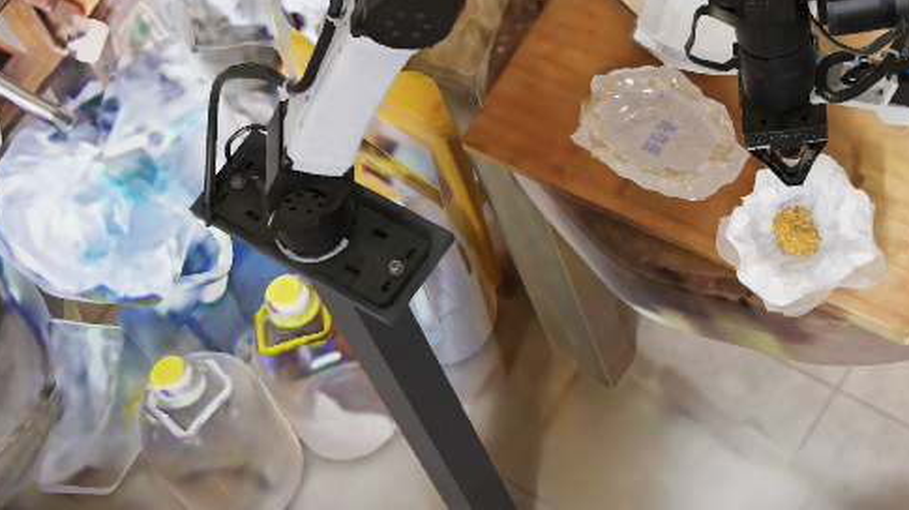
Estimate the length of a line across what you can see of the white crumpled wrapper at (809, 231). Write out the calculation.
Physical size ~ 12.6 cm
Edge pixels: (729, 262), (875, 206)
Size in the image = sqrt((875 - 729)**2 + (262 - 206)**2) = 156 px
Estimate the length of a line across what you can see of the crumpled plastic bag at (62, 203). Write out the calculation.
Physical size ~ 24.7 cm
Edge pixels: (7, 148), (161, 301)
Size in the image = sqrt((161 - 7)**2 + (301 - 148)**2) = 217 px
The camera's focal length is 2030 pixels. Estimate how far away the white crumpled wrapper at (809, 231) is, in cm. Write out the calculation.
Depth = focal length * physical size / size in the image = 2030 * 12.6 / 156 = 164.0 cm
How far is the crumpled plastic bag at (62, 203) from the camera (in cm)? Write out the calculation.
Depth = focal length * physical size / size in the image = 2030 * 24.7 / 217 = 231.1 cm
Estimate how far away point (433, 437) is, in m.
2.071
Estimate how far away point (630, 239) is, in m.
1.705
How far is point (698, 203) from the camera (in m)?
1.696
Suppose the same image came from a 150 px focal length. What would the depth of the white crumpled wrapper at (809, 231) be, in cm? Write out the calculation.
Depth = focal length * physical size / size in the image = 150 * 12.6 / 156 = 12.1 cm
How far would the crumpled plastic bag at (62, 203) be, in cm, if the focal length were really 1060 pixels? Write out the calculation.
Depth = focal length * physical size / size in the image = 1060 * 24.7 / 217 = 120.7 cm
